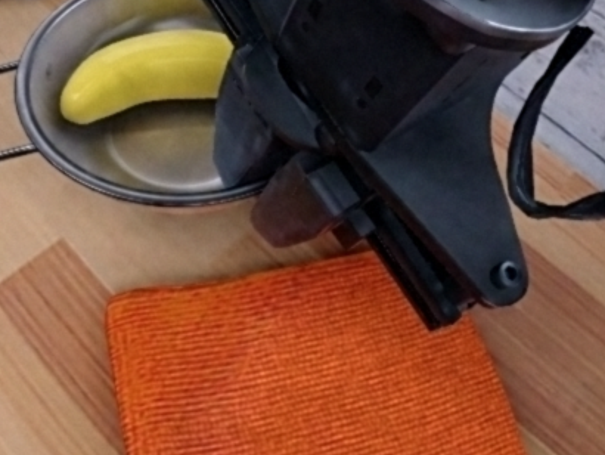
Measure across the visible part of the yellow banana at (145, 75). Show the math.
Actual size ≈ 2.0 cm
Endpoints: (138, 37), (151, 100)
Size in the image = √((151 − 138)² + (100 − 37)²) = 64 px
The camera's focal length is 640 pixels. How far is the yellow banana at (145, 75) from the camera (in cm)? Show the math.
Distance = focal length × actual size / size in the image = 640 × 2.0 / 64 = 20.0 cm
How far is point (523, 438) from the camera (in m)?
0.183
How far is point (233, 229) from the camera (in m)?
0.211
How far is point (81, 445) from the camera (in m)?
0.159
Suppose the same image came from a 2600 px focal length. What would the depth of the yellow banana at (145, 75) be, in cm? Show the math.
Distance = focal length × actual size / size in the image = 2600 × 2.0 / 64 = 81.2 cm
